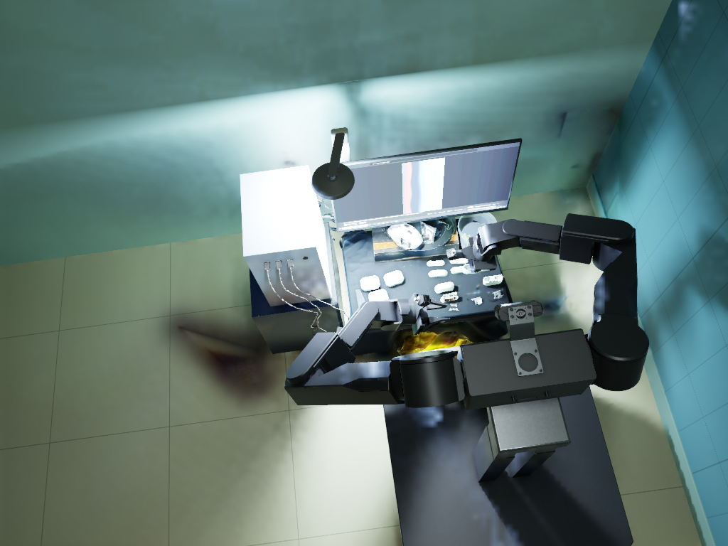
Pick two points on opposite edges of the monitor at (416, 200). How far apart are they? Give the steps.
Physical size ≈ 52.3 cm
Endpoints: (333, 212), (511, 188)
Apparent size = √((511 - 333)² + (212 - 188)²) = 180 px
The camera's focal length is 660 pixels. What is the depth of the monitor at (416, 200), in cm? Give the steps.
Depth = focal length × physical size / apparent size = 660 × 52.3 / 180 = 191.8 cm
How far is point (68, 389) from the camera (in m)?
2.268
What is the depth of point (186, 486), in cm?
210.6
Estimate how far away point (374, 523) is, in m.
2.027
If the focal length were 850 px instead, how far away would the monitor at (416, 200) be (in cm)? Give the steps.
Depth = focal length × physical size / apparent size = 850 × 52.3 / 180 = 247.0 cm
